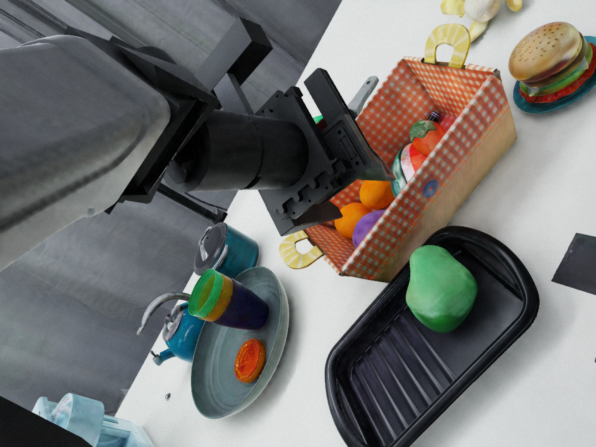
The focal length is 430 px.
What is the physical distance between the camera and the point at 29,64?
146mm

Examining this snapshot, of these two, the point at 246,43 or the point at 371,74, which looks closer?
the point at 246,43

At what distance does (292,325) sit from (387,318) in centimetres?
19.3

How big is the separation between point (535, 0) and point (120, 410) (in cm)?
113.8

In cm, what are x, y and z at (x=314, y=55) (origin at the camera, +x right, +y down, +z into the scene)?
(4.3, -43.4, 110.8)

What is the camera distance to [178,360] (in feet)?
2.967

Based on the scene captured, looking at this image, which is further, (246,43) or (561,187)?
(561,187)

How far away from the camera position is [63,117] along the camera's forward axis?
0.441 ft

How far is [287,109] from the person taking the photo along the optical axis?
35.5 cm

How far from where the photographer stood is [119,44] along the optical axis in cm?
22.8

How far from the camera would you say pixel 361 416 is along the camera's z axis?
466mm

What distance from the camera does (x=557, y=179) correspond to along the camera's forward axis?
1.412 feet

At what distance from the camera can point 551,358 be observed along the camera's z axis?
360mm

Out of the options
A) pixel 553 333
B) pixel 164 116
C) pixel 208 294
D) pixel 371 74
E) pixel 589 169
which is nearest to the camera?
pixel 164 116

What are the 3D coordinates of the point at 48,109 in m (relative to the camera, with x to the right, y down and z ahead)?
(-0.077, -0.035, 0.132)

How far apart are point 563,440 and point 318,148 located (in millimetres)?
293

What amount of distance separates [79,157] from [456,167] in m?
0.411
